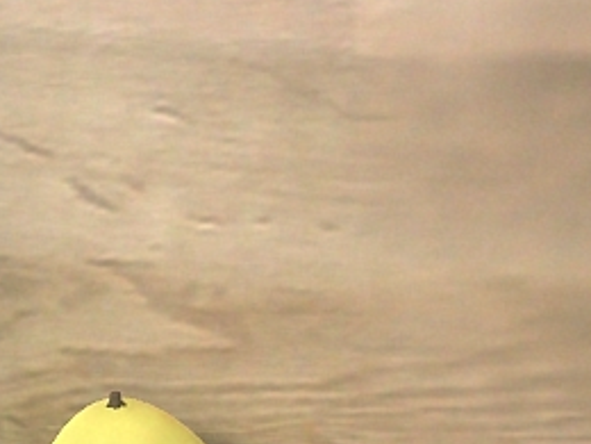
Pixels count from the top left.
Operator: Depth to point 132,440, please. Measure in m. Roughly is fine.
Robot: 0.13 m
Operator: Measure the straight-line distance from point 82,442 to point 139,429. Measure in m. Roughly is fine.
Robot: 0.01 m
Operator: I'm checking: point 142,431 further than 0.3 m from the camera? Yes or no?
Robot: no
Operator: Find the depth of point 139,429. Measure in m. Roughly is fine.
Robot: 0.13 m
